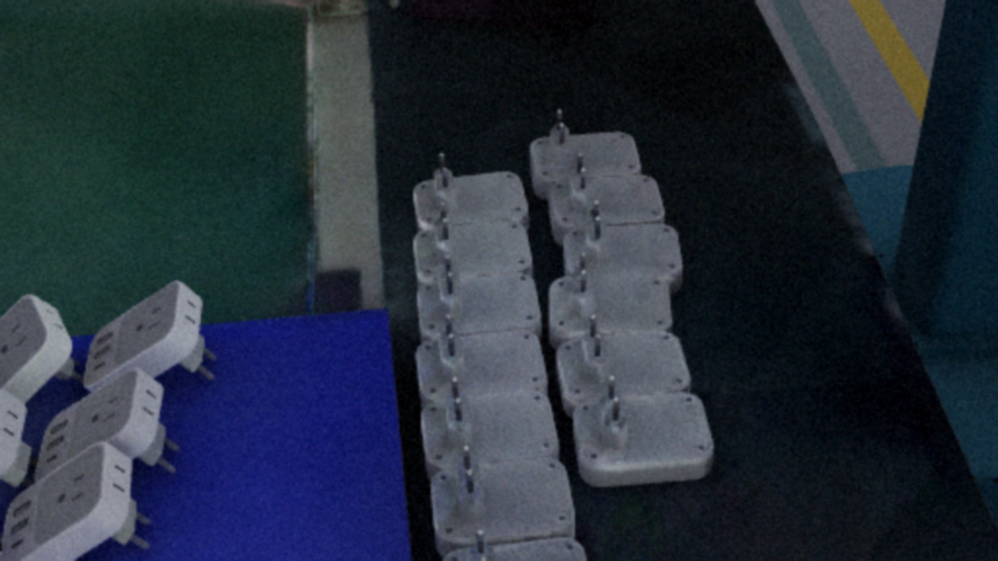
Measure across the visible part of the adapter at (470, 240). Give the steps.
Actual span ≈ 8.4 cm
Edges: (413, 247), (526, 235)
Span in the image = √((526 - 413)² + (247 - 235)²) = 114 px
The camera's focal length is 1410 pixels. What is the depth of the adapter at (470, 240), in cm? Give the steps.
Distance = focal length × actual span / span in the image = 1410 × 8.4 / 114 = 103.9 cm
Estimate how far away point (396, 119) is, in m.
1.212
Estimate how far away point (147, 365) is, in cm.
91.8
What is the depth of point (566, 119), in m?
1.204
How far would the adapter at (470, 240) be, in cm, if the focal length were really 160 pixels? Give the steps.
Distance = focal length × actual span / span in the image = 160 × 8.4 / 114 = 11.8 cm
